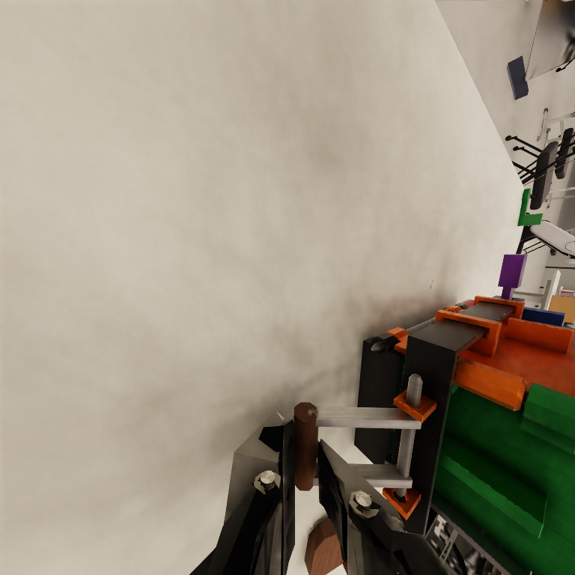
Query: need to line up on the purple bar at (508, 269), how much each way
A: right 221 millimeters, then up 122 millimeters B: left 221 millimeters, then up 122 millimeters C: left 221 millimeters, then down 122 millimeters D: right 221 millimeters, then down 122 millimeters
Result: A: right 221 millimeters, then up 122 millimeters
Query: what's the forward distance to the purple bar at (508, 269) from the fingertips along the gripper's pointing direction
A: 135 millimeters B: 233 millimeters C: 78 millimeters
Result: C: 78 millimeters
